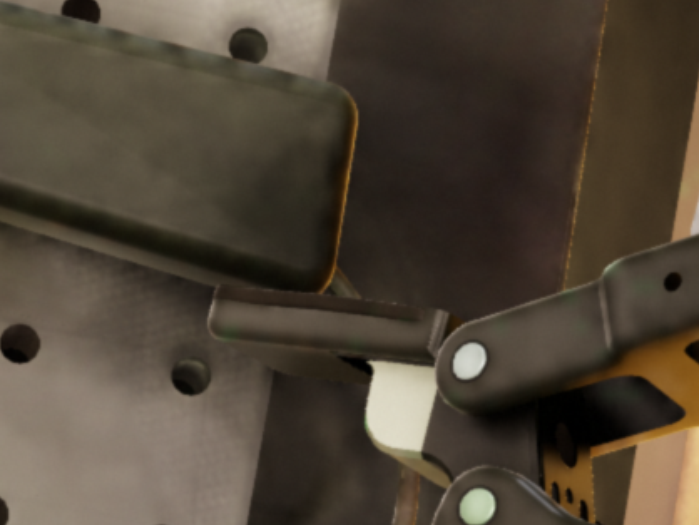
### Range to the spot at pixel (529, 318) in centimeters? Just the number.
46.2

### what is distance between the spot at pixel (500, 253) and the spot at pixel (96, 355)
Use centimeters. Just the number.
6.9

### how about the spot at pixel (622, 254), is it farther than 56 cm from the camera
Write 1 for yes and 0 for no.
1

### please estimate depth for the spot at pixel (153, 35)
Use centimeters. Just the number.
54.9

### Distance of the spot at pixel (622, 254) relative to the spot at pixel (345, 372) in centimeters? Just the number.
86.2

### Which one is closer up, the spot at pixel (500, 253) or the spot at pixel (345, 372)?
spot at pixel (345, 372)

### I'm wondering how far the spot at pixel (24, 54) is from the spot at pixel (153, 35). Use centimeters. Just the number.
2.7

